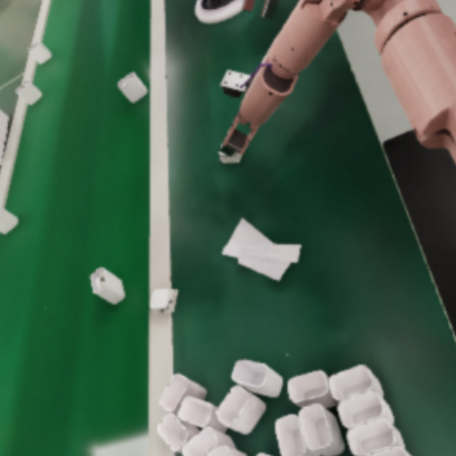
The small white plastic case near (235, 408) is approximately 0.046 m in width.
Weighing the small white plastic case near (235, 408) against the green conveyor belt near (78, 402) for camera distance, the nearer is the small white plastic case.
